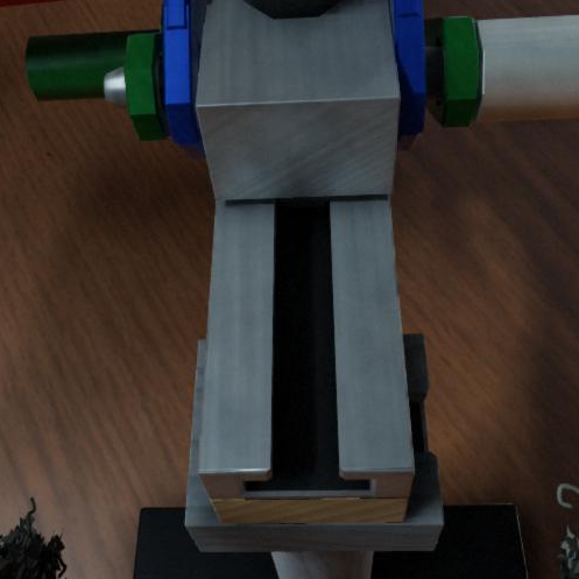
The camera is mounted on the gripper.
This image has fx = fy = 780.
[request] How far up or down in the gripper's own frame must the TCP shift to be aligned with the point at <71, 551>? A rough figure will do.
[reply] Go 10 centimeters down.
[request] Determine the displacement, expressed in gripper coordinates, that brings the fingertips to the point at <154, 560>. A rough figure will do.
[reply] Move the gripper 4 centimeters to the left, 9 centimeters down and 9 centimeters forward.
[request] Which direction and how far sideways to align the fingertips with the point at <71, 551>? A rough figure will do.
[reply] I'd say 6 centimeters to the left.
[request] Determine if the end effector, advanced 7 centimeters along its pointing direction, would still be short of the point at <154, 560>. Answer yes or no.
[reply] Yes
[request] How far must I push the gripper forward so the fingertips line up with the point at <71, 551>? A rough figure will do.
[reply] 10 centimeters ahead.
